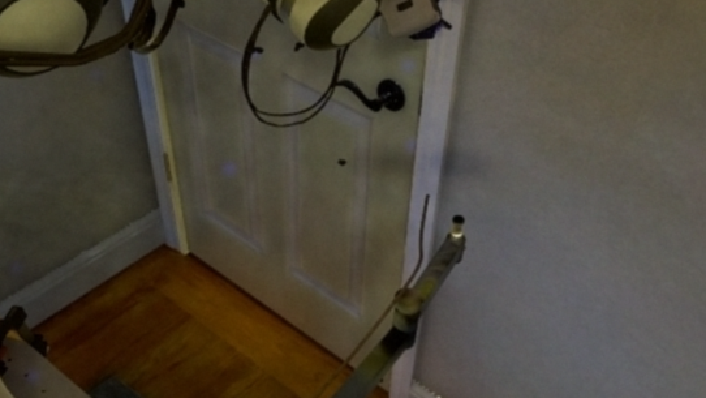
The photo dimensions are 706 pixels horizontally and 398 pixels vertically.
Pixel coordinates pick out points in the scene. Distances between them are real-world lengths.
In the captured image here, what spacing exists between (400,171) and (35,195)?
995 millimetres

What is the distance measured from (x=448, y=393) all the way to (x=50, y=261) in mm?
1130

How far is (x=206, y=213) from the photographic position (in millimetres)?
2110

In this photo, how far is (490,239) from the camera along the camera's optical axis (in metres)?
1.378

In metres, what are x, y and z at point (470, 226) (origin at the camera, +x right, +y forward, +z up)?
(0.230, 1.395, -0.053)

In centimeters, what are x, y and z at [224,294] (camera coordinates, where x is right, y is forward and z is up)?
(-38.0, 218.1, -28.4)

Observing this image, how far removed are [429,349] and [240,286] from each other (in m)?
0.721

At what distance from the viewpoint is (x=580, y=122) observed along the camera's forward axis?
1.119 metres

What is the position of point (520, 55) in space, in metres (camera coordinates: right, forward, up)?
(0.266, 1.131, 0.227)

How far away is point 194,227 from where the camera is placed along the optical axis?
7.190ft

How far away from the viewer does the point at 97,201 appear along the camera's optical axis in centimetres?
204.5

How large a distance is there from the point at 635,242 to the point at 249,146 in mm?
972

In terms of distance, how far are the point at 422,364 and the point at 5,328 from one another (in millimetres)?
970

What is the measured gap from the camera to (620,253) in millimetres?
1192

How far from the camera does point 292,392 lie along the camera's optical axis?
1.927 metres

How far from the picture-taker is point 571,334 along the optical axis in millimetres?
1361

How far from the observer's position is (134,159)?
2.084 meters

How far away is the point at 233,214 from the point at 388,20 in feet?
3.906
